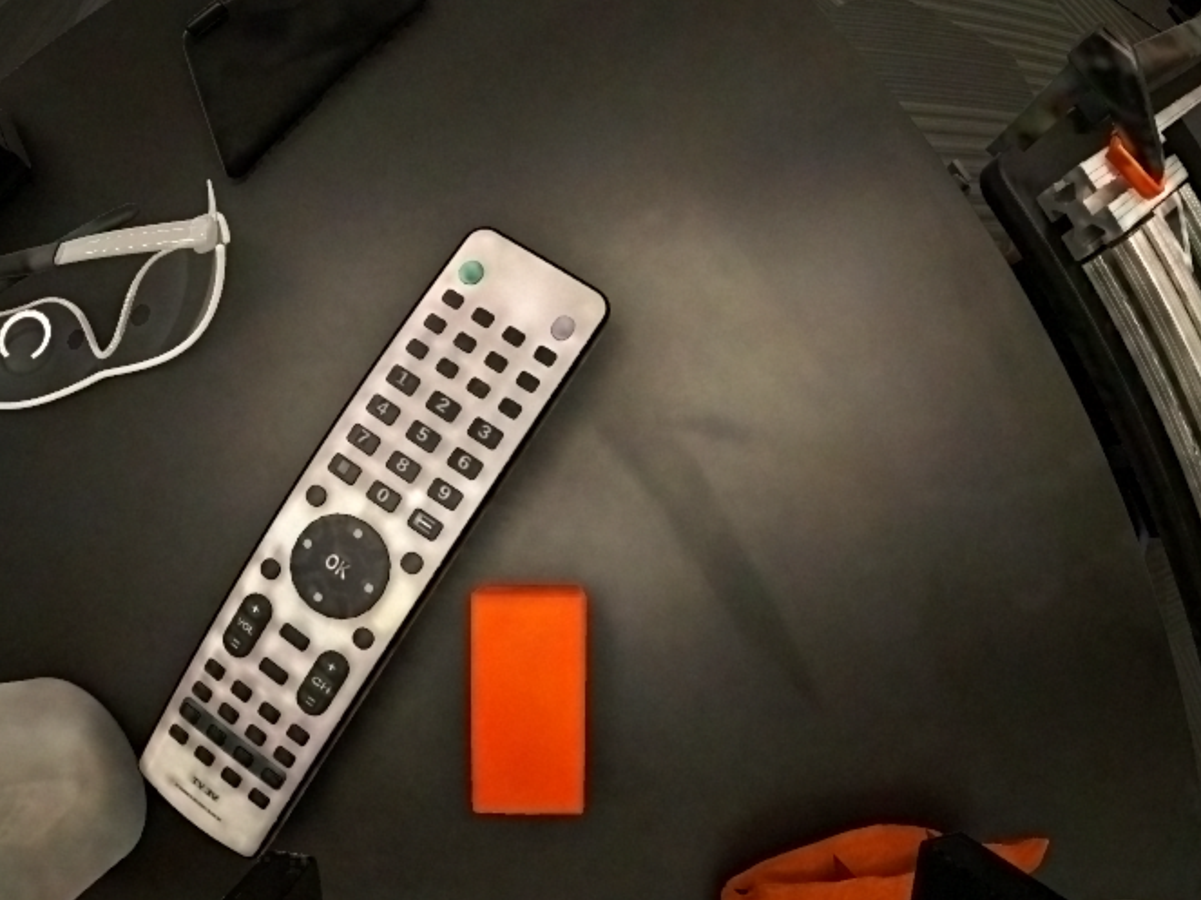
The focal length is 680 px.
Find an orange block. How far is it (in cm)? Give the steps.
Position in the image: (511, 752)
Edge pixels: (470, 699), (585, 699)
Size in the image = 585 − 470 = 115 px
True size ≈ 2.9 cm
Depth = focal length × true size / size in the image = 680 × 2.9 / 115 = 17.1 cm
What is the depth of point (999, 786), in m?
0.190
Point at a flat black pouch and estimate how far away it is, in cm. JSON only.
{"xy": [276, 38], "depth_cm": 21.1}
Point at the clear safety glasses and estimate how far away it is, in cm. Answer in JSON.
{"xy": [17, 364], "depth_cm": 20.1}
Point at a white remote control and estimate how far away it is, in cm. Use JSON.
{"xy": [357, 584], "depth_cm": 17.7}
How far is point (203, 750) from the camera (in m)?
0.168
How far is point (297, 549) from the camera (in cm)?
17.8
